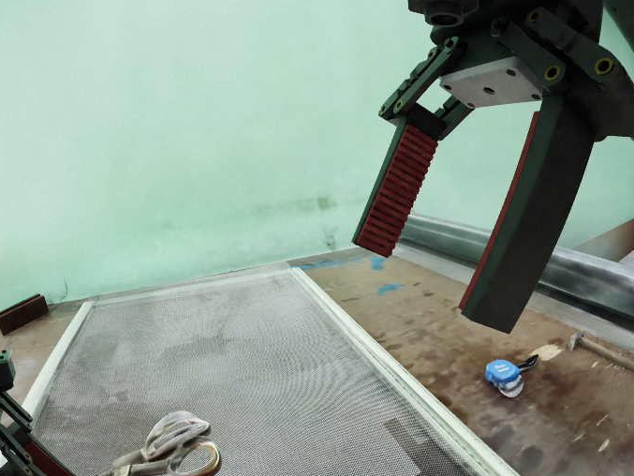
- point <26, 271> distance from the wooden handled hammer at pixel <627, 364>: 167.2 cm
- point <299, 32> distance from the dark brown block at pixel <13, 322>: 140.3 cm
- the blue tape measure at pixel <493, 373> distance from the scissors at pixel <134, 467>: 54.0 cm
- point <510, 158> distance from point <420, 209>: 74.4 cm
- point <483, 312> distance from point <131, 117>: 118.5 cm
- viewer distance to the scissors at pixel <134, 467>: 22.0 cm
- nearer item, the blue tape measure at pixel <493, 373> vs the dark brown block at pixel <13, 322>: the blue tape measure
- nearer the camera, the wooden handled hammer at pixel <627, 364> or point <26, 271>: the wooden handled hammer at pixel <627, 364>
